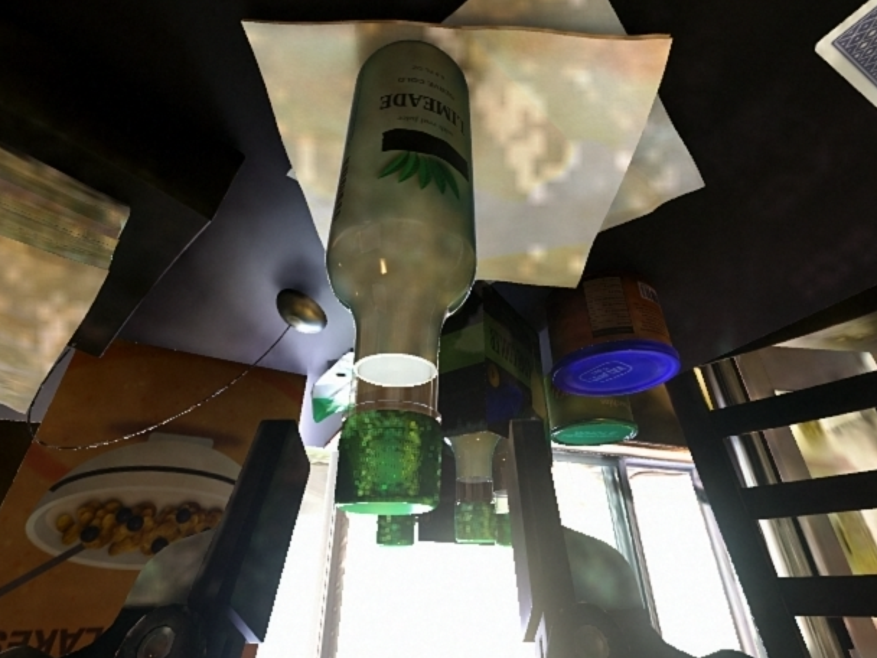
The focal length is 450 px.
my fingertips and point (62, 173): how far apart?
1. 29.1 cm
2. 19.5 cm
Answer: 2
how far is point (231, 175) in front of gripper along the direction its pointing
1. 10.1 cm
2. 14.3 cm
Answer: 2
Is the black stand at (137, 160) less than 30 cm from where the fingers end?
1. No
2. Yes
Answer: 2
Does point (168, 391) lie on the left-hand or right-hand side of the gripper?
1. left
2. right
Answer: 1
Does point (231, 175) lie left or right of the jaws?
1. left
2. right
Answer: 1
